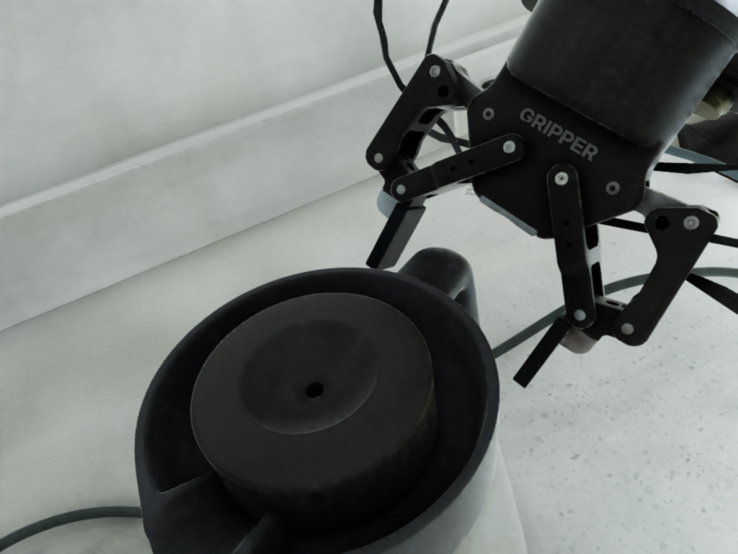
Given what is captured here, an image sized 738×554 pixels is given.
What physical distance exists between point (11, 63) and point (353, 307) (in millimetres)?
394

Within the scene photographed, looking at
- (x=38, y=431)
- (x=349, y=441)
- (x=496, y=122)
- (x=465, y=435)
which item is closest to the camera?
(x=349, y=441)

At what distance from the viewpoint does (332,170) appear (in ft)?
2.031

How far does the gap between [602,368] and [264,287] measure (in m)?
0.263

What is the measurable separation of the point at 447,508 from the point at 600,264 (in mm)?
141

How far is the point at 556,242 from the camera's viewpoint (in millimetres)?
247

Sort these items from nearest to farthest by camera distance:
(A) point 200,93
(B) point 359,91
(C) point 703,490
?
1. (C) point 703,490
2. (A) point 200,93
3. (B) point 359,91

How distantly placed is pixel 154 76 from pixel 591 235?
15.95 inches

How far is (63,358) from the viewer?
0.509 m

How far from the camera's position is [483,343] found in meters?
0.220

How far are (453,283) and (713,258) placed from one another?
0.315 meters

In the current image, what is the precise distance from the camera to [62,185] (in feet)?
1.711

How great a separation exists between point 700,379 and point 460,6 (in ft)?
1.388

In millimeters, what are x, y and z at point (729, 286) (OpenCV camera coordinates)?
(272, 7, 452)

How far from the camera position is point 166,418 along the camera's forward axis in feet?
0.760

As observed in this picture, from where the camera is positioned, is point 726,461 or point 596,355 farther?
point 596,355

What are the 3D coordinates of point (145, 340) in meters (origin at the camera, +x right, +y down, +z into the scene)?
(-0.190, 0.054, 0.510)

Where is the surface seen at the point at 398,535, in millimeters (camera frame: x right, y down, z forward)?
(8, 74, 171)

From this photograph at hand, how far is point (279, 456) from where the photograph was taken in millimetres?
189

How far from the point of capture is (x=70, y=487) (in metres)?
0.410

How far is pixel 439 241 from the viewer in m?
0.547

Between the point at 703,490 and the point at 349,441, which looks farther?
the point at 703,490
